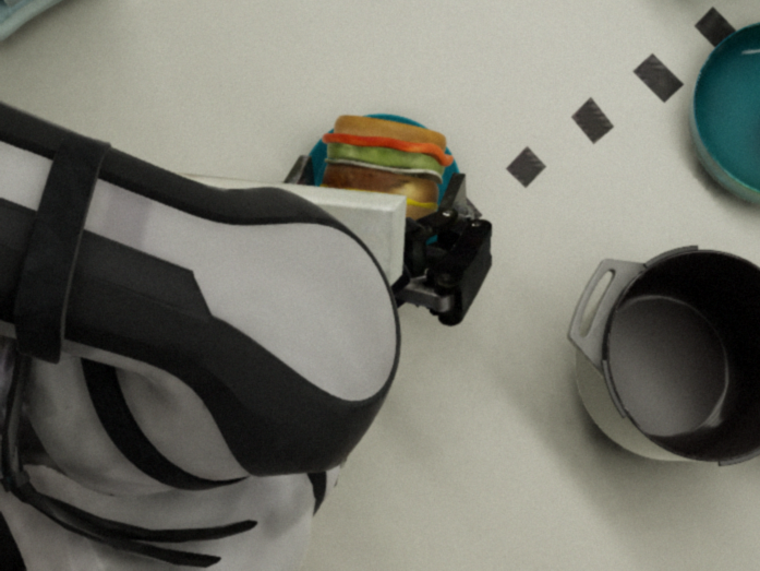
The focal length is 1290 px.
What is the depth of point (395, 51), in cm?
80.5
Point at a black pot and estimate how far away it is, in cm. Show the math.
Position in the image: (665, 373)
Edges: (683, 246), (717, 461)
Span in pixels = √((717 - 683)² + (461 - 246)²) = 218 px
Actual span ≈ 11.7 cm
Distance = focal length × actual span / span in pixels = 1290 × 11.7 / 218 = 69.2 cm
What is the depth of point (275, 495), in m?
0.518
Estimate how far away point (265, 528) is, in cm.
50.7
